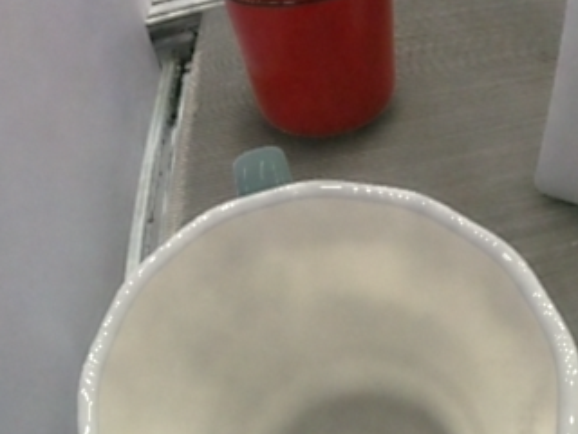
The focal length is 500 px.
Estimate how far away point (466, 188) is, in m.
0.24
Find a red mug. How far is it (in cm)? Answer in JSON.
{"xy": [306, 37], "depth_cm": 22.4}
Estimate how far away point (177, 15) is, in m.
0.41
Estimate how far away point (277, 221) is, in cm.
10.1
